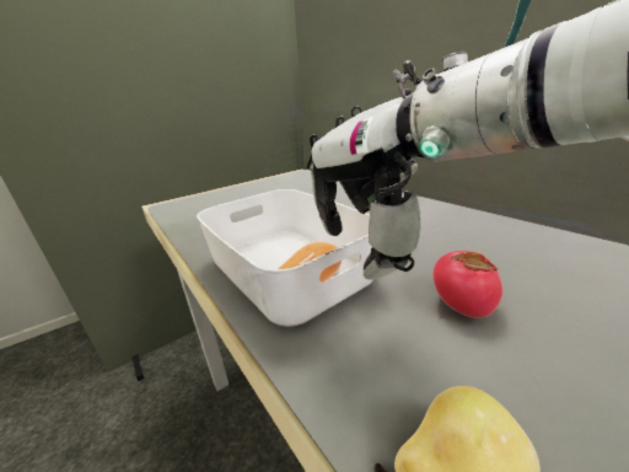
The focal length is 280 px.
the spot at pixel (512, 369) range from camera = 285 mm.
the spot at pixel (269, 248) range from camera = 547 mm.
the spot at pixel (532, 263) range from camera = 450 mm.
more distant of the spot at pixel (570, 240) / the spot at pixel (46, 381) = The spot at pixel (46, 381).
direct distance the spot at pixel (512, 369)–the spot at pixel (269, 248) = 402 mm.
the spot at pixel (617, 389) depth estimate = 260 mm.
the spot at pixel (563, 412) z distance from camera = 245 mm.
